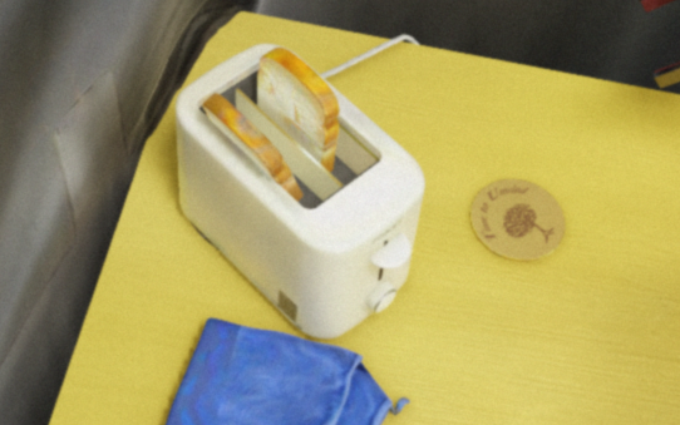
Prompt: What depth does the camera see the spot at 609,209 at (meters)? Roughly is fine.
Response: 1.07 metres

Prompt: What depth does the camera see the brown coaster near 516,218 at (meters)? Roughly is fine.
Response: 1.05 metres

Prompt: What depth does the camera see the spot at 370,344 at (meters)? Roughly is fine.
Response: 0.96 metres

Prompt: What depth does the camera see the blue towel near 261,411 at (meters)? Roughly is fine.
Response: 0.89 metres

